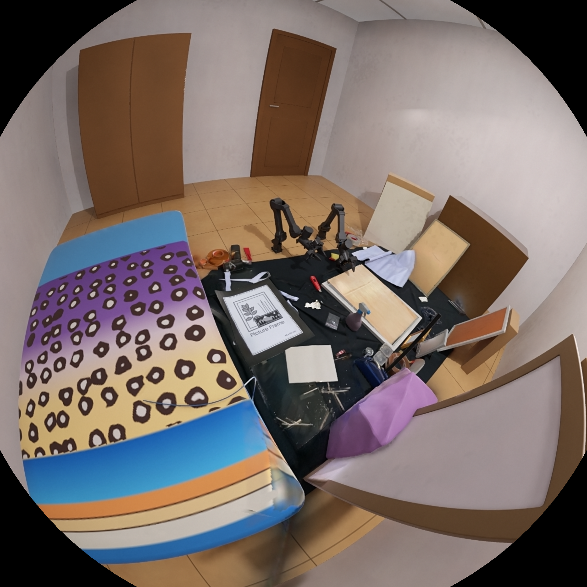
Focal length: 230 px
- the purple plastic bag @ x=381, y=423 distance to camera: 2 feet
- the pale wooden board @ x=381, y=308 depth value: 5 feet
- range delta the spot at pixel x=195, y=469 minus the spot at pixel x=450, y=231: -3 feet
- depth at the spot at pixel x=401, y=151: 7 feet
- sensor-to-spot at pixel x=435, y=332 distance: 5 feet
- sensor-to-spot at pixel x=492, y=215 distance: 5 feet
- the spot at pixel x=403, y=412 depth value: 2 feet
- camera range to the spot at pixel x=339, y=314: 4 feet
